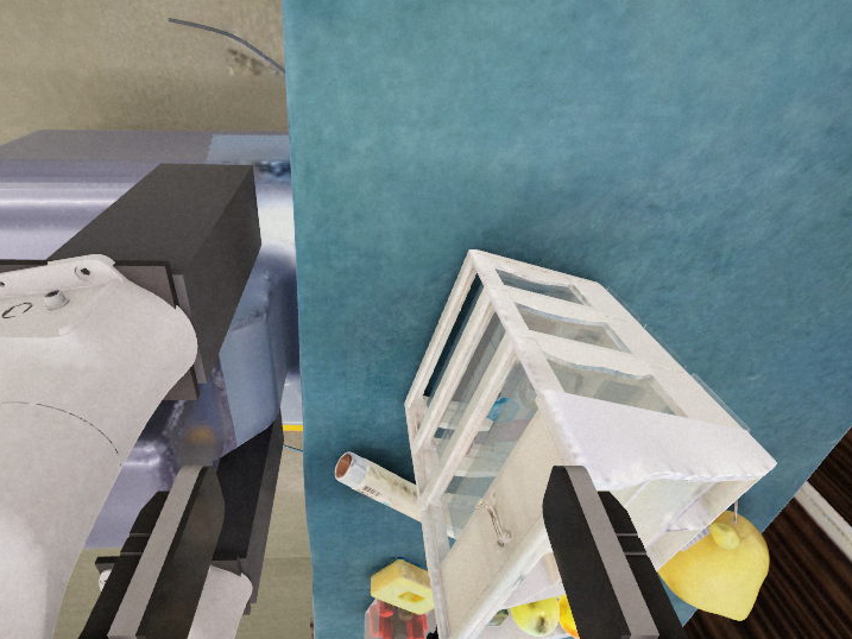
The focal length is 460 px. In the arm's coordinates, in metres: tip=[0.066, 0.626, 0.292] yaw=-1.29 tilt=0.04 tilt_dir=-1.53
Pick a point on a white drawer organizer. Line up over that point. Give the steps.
White drawer organizer: pixel (556, 365)
Spot straight below the gripper: (368, 150)
Offset right in the picture ~ 0.128 m
Offset up in the picture ~ -0.113 m
Picture right, in the arm's axes = (cos(yaw), sin(yaw)) = (cos(-1.29), sin(-1.29)) = (0.277, -0.961)
Picture up, in the arm's axes = (-sin(yaw), cos(yaw)) = (0.961, 0.277)
Move = offset right * picture right + offset up * picture up = 0.128 * (0.277, -0.961) + (-0.113) * (0.961, 0.277) = (-0.073, -0.154) m
Target = tip + move = (0.066, 0.626) + (-0.073, -0.154) = (-0.007, 0.472) m
Length of the move = sqrt((-0.073)**2 + (-0.154)**2) = 0.170 m
Lined up before the move (within 0.02 m)? 0.170 >= 0.02, so no
